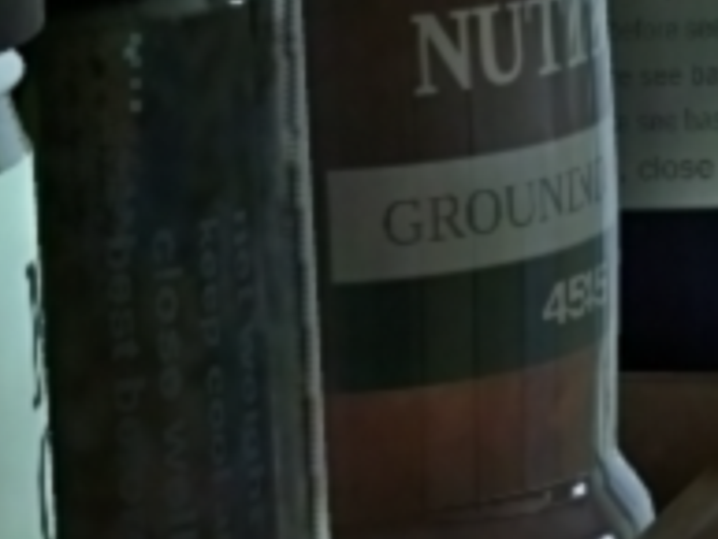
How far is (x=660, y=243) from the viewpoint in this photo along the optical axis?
443mm

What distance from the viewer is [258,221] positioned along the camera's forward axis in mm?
366

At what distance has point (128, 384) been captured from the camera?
14.16 inches

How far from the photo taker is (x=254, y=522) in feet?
1.207

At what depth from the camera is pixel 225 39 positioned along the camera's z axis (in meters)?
0.362

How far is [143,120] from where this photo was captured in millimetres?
358
